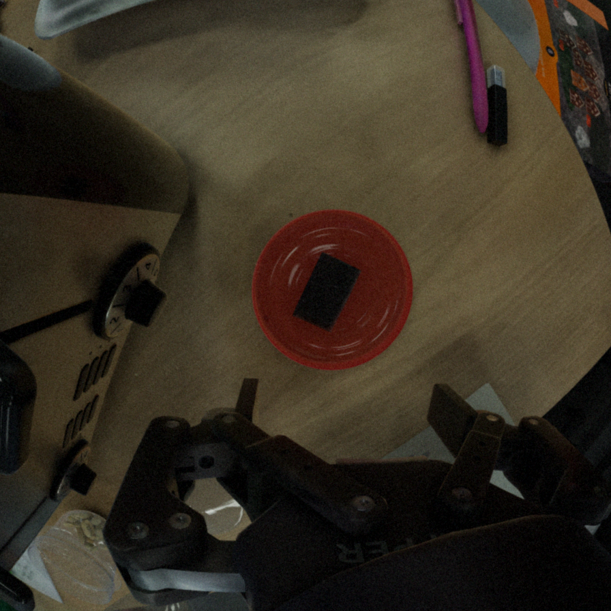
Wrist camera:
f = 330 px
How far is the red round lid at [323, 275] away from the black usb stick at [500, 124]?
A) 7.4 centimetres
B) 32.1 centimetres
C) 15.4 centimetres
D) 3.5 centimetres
C) 15.4 centimetres

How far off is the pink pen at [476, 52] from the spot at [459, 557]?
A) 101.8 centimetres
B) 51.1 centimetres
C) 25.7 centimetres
C) 25.7 centimetres

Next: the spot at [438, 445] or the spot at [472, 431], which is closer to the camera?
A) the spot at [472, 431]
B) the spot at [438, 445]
A) the spot at [472, 431]

